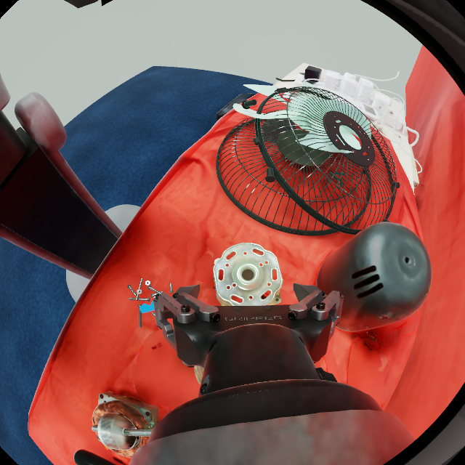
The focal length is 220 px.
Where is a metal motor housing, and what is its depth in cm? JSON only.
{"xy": [238, 275], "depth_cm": 22.6}
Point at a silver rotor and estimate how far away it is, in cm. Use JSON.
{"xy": [114, 423], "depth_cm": 12.9}
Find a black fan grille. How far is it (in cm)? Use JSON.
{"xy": [272, 174], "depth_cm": 22.4}
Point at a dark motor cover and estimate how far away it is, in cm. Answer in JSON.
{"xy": [384, 260], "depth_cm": 14.6}
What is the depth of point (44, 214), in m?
0.331
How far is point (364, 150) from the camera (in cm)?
26.2
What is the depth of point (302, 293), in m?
0.182
